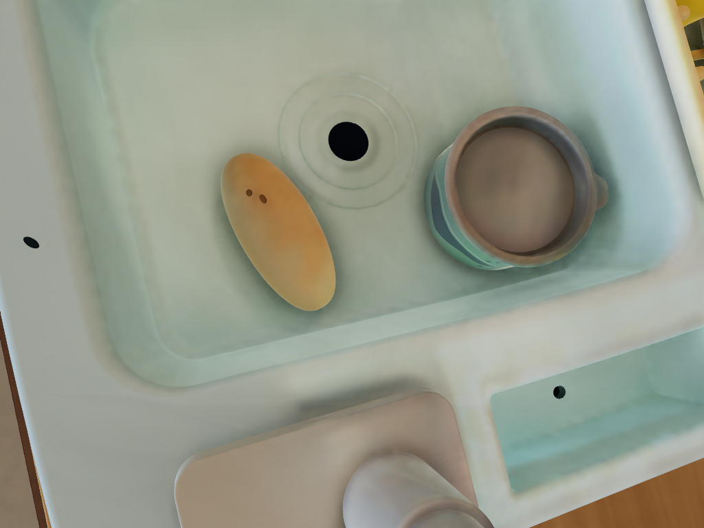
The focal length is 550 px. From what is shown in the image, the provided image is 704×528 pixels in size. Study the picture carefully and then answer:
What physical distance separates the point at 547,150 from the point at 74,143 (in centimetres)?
17.9

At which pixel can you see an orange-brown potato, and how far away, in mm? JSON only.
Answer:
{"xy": [264, 226], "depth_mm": 202}

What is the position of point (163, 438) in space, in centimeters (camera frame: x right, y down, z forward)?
(-5.5, 5.0, 15.9)

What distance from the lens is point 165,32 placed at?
0.231m

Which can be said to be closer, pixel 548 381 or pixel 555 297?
pixel 555 297

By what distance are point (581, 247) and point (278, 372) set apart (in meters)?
0.158

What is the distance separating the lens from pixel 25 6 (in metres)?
0.166

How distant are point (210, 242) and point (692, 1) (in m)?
0.219

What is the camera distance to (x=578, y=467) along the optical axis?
18.8cm

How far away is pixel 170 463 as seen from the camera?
159mm

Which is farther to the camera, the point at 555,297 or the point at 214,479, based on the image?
the point at 555,297

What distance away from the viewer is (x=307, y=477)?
0.159 metres

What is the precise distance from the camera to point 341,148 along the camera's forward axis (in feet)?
0.867

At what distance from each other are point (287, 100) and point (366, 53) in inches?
1.69

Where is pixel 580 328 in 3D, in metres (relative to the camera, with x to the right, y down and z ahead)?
(0.079, 0.022, 0.190)

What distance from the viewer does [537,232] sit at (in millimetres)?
226

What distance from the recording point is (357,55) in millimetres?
248

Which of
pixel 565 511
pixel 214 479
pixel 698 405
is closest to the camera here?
pixel 214 479
